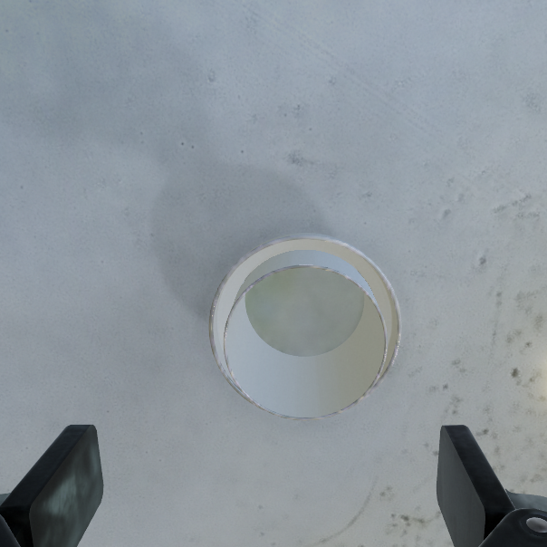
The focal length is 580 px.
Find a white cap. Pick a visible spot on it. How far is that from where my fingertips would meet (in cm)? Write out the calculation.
Where the fingertips would meet: pixel (272, 433), depth ≈ 16.1 cm
White cap: pixel (286, 334), depth ≈ 27.0 cm
Ahead = object depth - fingertip depth = 27.0 - 16.1 = 10.9 cm
Right of the fingertips ≈ 0.1 cm
Down from the fingertips ≈ -1.9 cm
Distance = √(ahead² + right² + down²) = √(10.9² + 0.1² + (-1.9)²) = 11.1 cm
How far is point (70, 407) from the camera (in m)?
0.278
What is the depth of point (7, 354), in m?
0.271
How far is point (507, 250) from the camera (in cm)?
26.2
